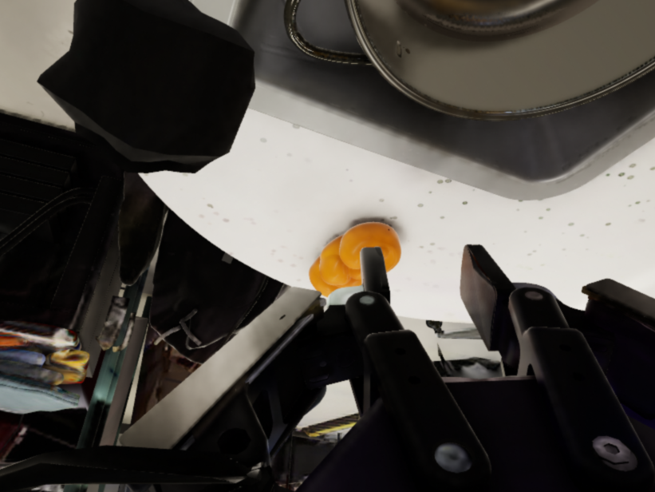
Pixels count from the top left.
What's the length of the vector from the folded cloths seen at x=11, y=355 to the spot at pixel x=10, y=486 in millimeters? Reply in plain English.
I'd say 889 mm.
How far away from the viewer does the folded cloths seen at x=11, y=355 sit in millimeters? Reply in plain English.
Its depth is about 775 mm.
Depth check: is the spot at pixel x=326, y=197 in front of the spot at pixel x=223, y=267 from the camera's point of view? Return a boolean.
true
